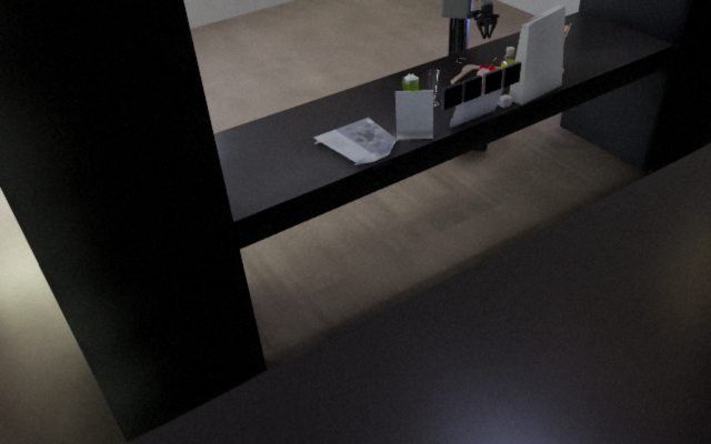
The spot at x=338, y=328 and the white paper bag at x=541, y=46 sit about 148 cm from each other.
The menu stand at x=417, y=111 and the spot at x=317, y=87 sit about 222 cm from each other.
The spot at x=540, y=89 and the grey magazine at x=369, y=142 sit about 83 cm from each other.
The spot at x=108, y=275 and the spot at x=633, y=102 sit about 284 cm from each other.
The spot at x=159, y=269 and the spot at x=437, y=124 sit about 128 cm from each other.
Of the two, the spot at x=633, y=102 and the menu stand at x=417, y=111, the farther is the spot at x=633, y=102.
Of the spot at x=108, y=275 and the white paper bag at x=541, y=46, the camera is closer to the spot at x=108, y=275.
